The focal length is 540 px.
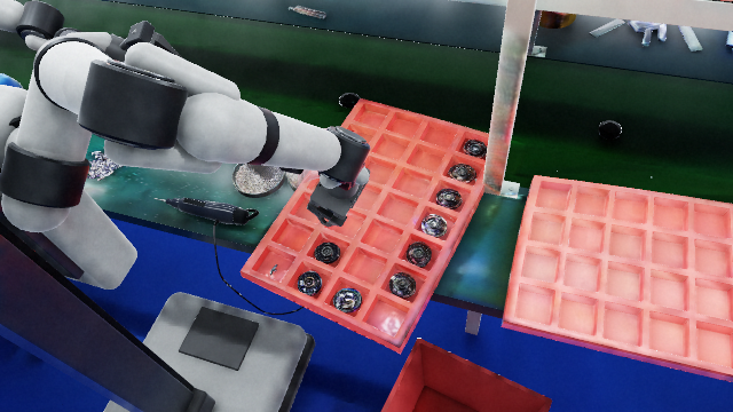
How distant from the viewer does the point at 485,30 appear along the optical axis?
1436 mm

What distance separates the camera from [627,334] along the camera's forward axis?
36.43 inches

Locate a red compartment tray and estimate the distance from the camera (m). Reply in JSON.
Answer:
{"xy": [400, 183], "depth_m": 1.153}

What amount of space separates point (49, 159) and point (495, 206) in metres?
0.793

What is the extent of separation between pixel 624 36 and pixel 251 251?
1.071 meters

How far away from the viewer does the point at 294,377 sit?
5.229 ft

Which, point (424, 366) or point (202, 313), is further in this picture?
point (202, 313)

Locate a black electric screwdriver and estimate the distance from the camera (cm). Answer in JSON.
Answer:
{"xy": [194, 205], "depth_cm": 113.7}

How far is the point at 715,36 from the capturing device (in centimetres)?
134.0

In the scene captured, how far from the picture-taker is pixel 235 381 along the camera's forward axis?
1.511 metres

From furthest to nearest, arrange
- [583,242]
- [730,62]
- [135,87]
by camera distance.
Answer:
[730,62] > [583,242] > [135,87]

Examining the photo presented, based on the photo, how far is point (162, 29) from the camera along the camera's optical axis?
1.576m

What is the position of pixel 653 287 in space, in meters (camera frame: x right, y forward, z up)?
(0.517, 0.970, -0.148)

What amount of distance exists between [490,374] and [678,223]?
57.9 centimetres

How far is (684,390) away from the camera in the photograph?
1571mm

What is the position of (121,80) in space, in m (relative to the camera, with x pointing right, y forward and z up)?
(-0.213, 0.468, 0.109)

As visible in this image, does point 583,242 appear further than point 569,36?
No

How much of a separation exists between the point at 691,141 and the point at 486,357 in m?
0.870

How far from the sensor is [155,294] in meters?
1.923
